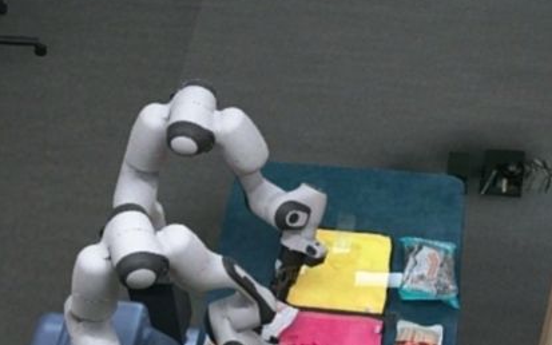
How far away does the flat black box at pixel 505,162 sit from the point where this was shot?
The depth is 14.9 feet.
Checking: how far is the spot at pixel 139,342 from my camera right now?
It's about 10.6 feet away.
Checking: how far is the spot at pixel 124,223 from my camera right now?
Estimated at 8.6 feet.
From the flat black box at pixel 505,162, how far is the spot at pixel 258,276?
~5.0 feet
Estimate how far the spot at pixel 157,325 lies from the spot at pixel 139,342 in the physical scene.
Just about 1.1 feet.
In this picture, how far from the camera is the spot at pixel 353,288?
That's 10.9 feet.
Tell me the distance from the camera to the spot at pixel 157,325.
The spot at pixel 157,325 sits about 11.7 feet away.
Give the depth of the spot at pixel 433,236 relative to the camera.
11.3 feet or so.
